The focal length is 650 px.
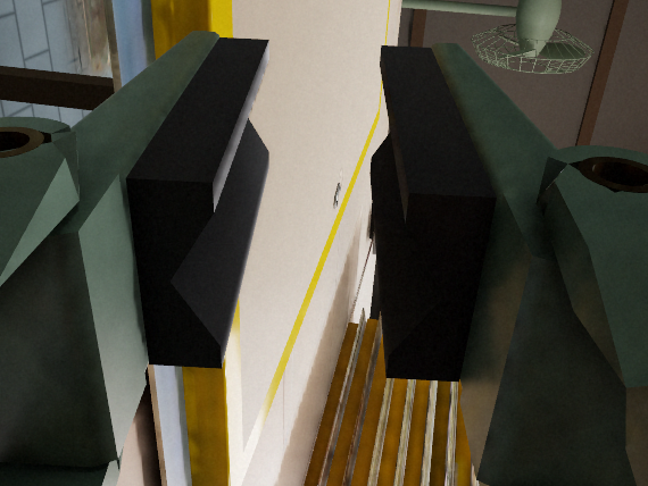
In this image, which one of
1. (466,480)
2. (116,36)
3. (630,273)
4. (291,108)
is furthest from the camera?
(466,480)

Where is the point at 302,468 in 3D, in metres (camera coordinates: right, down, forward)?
(-0.022, 0.240, 0.691)

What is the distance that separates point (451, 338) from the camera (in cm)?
6.4

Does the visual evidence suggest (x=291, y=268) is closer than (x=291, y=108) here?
No

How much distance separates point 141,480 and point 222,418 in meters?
0.04

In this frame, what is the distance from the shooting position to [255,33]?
20.9cm

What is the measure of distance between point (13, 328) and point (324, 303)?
626 mm

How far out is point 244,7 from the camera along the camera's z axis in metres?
0.20

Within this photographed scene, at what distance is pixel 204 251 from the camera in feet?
0.23

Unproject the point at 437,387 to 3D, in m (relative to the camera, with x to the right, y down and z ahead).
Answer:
(0.143, 0.184, 0.827)

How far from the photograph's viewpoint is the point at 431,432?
29.05 inches

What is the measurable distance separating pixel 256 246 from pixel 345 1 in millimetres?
188

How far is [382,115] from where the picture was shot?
1040 mm

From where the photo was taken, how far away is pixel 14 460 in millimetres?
57

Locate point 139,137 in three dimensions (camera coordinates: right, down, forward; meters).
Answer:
(-0.018, -0.010, 0.062)

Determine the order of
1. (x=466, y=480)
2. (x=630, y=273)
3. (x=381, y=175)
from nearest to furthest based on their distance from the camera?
(x=630, y=273) < (x=381, y=175) < (x=466, y=480)

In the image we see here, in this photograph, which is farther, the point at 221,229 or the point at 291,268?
the point at 291,268

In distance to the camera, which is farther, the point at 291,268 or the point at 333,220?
the point at 333,220

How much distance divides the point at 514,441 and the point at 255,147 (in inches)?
2.48

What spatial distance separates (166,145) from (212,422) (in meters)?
0.20

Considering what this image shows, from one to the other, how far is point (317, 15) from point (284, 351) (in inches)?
6.63

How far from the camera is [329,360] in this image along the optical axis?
78.9 cm

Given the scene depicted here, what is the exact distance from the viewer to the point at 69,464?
0.187 ft
